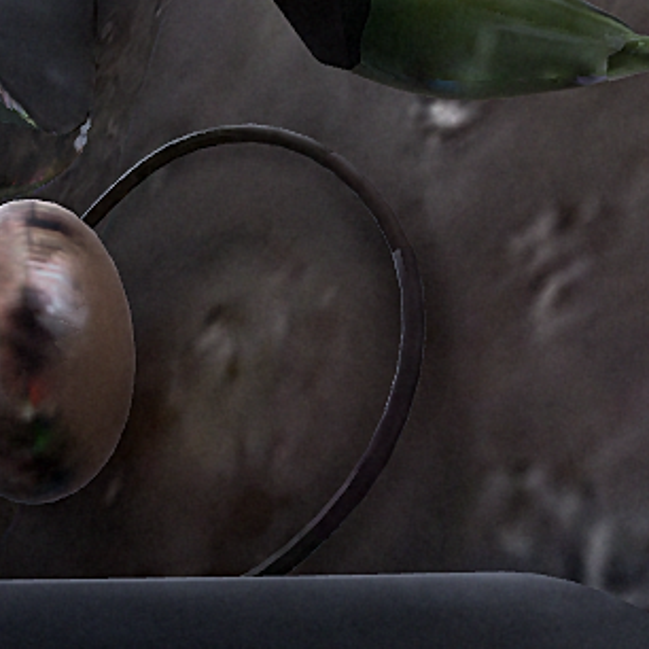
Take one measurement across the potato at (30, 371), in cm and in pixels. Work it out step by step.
Physical size ≈ 7.5 cm
Edge pixels: (12, 201), (45, 502)
Size in the image = √((45 - 12)² + (502 - 201)²) = 303 px
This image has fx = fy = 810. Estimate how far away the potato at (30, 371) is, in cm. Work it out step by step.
Depth = focal length · physical size / size in the image = 810 · 7.5 / 303 = 20.0 cm
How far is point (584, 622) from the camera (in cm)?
11.5
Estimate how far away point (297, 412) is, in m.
0.202
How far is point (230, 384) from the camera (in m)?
0.216
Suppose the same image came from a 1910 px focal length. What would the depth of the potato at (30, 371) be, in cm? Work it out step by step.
Depth = focal length · physical size / size in the image = 1910 · 7.5 / 303 = 47.3 cm
